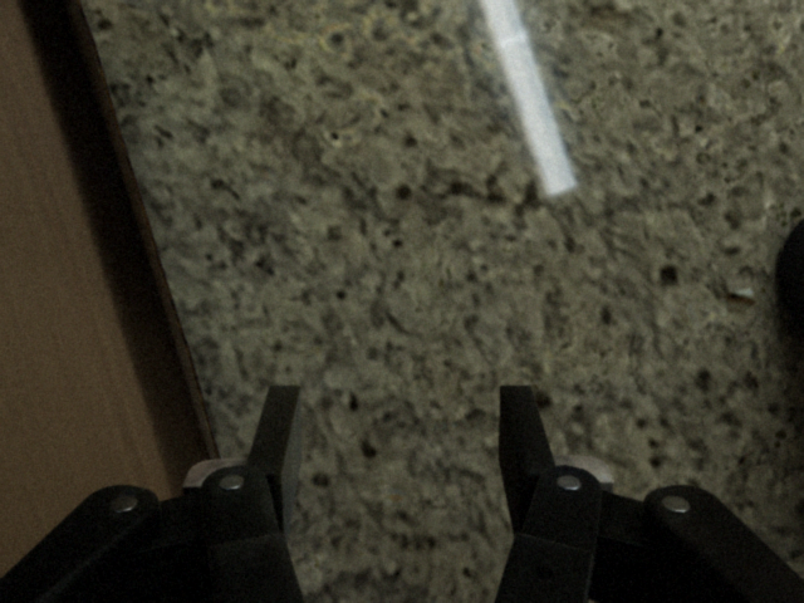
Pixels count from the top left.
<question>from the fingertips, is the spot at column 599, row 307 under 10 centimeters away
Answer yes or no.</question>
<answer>no</answer>
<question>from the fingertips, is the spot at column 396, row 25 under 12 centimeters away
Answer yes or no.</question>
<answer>no</answer>
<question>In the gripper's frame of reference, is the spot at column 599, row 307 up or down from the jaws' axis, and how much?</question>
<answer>down by 4.7 centimeters</answer>
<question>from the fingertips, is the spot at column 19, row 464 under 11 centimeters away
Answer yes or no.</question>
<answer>no</answer>
